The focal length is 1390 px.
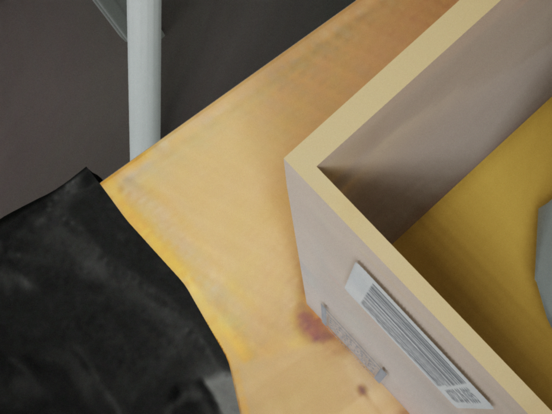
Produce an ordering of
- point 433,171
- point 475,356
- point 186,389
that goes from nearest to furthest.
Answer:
point 475,356, point 433,171, point 186,389

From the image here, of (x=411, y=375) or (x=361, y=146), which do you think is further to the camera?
(x=411, y=375)

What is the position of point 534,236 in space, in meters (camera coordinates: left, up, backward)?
(-0.117, -0.013, -0.629)

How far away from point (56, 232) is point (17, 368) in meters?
0.065

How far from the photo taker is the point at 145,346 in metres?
0.629

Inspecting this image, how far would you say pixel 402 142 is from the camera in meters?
0.398

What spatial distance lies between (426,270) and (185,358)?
116 millimetres

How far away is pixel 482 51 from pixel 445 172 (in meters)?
0.182

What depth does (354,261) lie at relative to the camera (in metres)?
0.361

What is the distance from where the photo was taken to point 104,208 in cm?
64.1

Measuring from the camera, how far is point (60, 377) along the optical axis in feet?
2.057

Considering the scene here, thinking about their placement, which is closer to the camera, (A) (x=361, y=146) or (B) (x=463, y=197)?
(A) (x=361, y=146)

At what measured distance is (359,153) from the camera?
0.359 meters

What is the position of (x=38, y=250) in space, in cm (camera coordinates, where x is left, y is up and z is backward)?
(10.9, -2.0, -63.8)

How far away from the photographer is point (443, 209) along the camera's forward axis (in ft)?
2.076

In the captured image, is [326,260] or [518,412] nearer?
[518,412]

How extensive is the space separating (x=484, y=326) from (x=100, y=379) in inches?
6.87

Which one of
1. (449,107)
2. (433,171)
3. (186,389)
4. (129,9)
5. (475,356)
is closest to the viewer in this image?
(475,356)

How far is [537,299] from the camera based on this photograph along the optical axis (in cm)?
62.4

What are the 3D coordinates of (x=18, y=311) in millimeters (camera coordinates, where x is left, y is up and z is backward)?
(117, -48, -633)

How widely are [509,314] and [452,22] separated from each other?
0.312 meters

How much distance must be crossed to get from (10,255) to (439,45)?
351mm

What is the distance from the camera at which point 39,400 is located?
2.050ft
